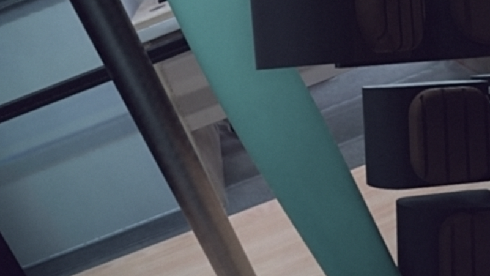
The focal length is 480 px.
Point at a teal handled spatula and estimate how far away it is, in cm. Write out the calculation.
Pixel: (222, 5)
Opposite edges: (235, 131), (308, 90)
Span in pixels = √((308 - 235)² + (131 - 90)²) = 84 px
Actual span ≈ 1.7 cm
Depth = focal length · actual span / span in pixels = 480 · 1.7 / 84 = 9.7 cm
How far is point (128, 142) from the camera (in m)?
1.614
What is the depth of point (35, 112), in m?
1.543
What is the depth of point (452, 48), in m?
0.066
